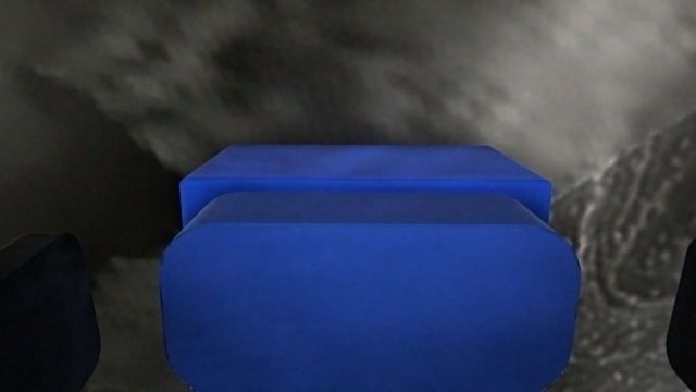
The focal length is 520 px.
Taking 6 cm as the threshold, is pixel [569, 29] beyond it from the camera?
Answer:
yep
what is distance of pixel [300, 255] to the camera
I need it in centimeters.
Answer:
7.1
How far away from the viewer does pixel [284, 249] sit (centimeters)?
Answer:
7.1
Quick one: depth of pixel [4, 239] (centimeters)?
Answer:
13.0
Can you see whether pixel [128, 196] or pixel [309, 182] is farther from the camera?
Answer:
pixel [128, 196]
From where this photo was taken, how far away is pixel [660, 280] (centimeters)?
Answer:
13.3
